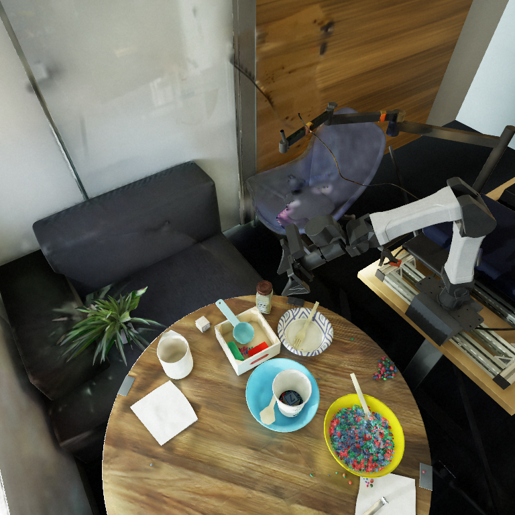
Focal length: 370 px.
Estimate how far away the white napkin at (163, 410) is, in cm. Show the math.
True span ≈ 12.9 cm
Edge pixels: (150, 392), (179, 432)
Span in pixels = √((179 - 150)² + (432 - 392)²) = 49 px
Distance from the camera = focal length × true span / span in pixels = 370 × 12.9 / 49 = 97.4 cm
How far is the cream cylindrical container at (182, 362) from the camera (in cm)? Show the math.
True span ≈ 12.5 cm
Edge pixels: (166, 332), (183, 377)
Span in pixels = √((183 - 166)² + (377 - 332)²) = 48 px
Distance from the camera = focal length × true span / span in pixels = 370 × 12.5 / 48 = 96.4 cm
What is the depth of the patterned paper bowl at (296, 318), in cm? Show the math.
True span ≈ 15.3 cm
Edge pixels: (277, 331), (333, 331)
Span in pixels = 333 - 277 = 56 px
Distance from the camera = focal length × true span / span in pixels = 370 × 15.3 / 56 = 101.1 cm
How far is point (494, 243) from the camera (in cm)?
133.1
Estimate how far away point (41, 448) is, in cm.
140.9
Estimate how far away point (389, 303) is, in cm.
131.8
